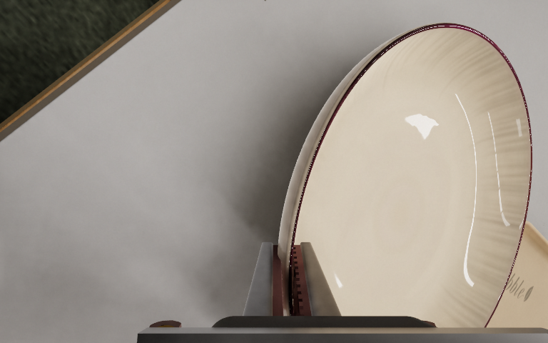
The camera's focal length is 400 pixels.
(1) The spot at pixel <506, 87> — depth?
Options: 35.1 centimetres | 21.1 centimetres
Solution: 21.1 centimetres
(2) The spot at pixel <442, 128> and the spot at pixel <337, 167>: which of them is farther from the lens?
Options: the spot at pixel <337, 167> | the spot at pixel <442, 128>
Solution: the spot at pixel <442, 128>
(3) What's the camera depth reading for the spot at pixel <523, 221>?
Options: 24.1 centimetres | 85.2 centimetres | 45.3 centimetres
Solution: 24.1 centimetres
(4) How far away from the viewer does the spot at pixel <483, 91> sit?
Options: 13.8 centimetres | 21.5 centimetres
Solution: 21.5 centimetres
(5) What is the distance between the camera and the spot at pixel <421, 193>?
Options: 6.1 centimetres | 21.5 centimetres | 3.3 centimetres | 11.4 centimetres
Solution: 21.5 centimetres
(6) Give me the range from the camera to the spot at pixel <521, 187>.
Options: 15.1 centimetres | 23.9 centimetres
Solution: 23.9 centimetres
